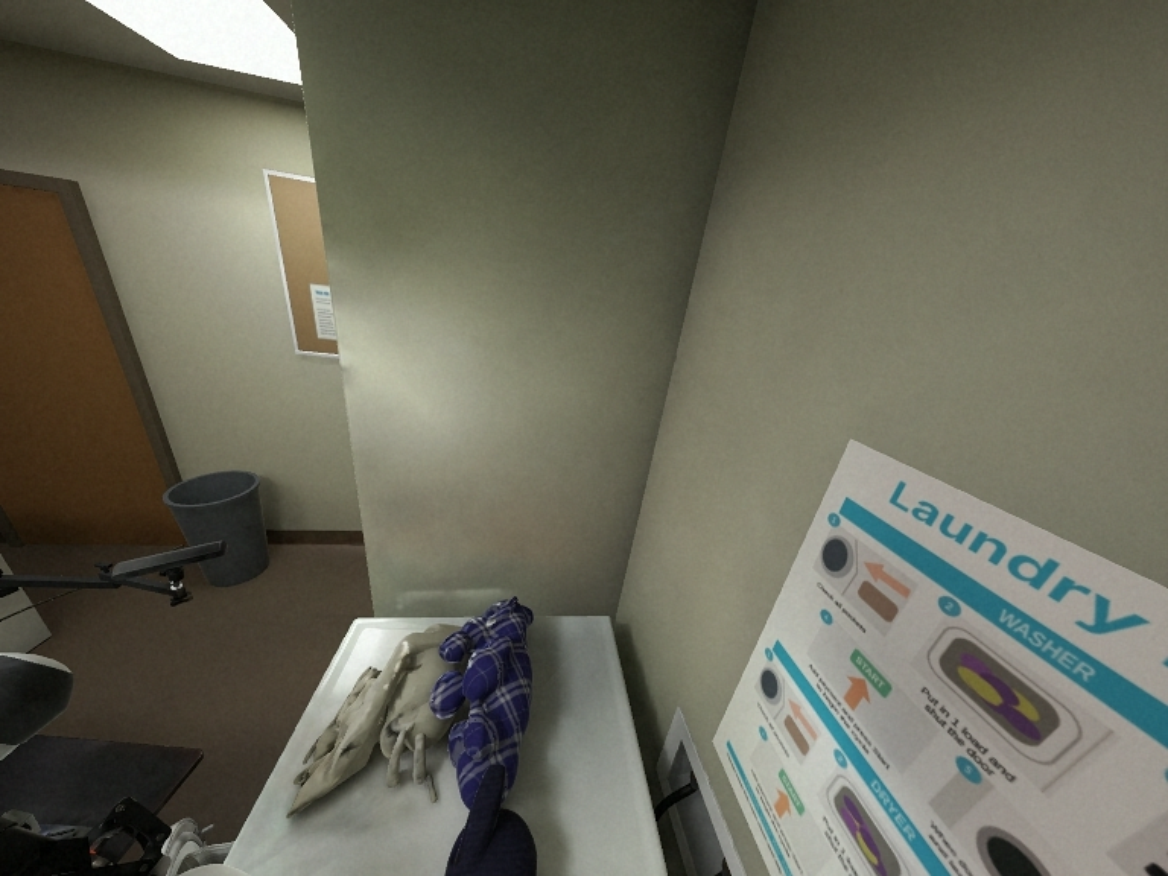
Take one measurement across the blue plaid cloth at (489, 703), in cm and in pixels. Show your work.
Real span ≈ 18.5 cm
Endpoints: (429, 702), (530, 704)
Span in the image = √((530 − 429)² + (704 − 702)²) = 101 px
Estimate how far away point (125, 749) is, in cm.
90.6
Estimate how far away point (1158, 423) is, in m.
0.222
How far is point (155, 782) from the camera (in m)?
0.858
